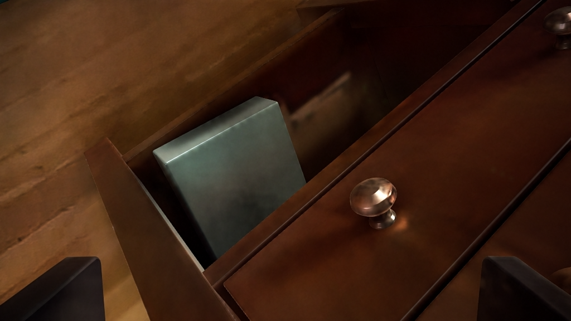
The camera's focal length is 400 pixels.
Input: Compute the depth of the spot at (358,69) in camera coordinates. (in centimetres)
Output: Somewhere near 62.5 cm.
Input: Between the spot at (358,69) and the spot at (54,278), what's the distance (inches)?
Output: roughly 23.4 in
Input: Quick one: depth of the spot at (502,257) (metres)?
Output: 0.086 m from the camera.
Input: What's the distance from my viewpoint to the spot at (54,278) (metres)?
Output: The camera is 0.076 m from the spot at (54,278).
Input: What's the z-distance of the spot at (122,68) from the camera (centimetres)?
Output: It's 57.5 cm away.
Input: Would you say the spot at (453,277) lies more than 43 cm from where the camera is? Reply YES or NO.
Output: NO.
